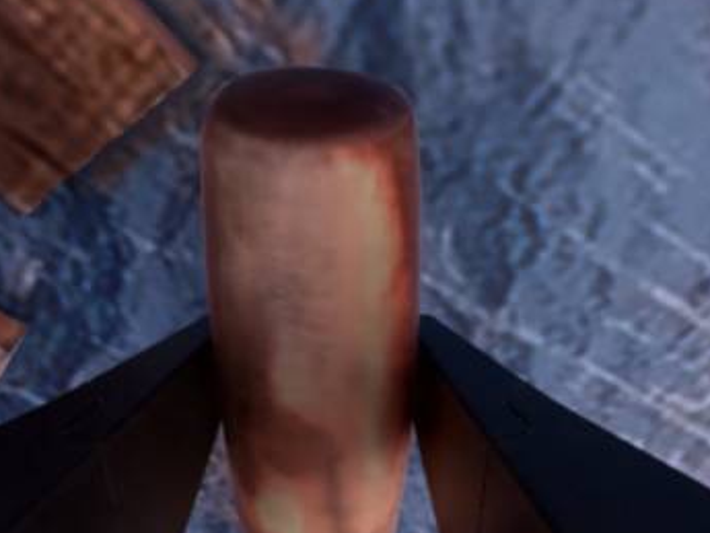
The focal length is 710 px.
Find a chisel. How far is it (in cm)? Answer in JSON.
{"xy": [322, 441], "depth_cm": 10.7}
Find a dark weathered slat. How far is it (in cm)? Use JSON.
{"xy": [27, 77], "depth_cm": 12.9}
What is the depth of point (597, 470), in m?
0.072
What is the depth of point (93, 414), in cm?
8.5
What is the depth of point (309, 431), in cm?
10.5
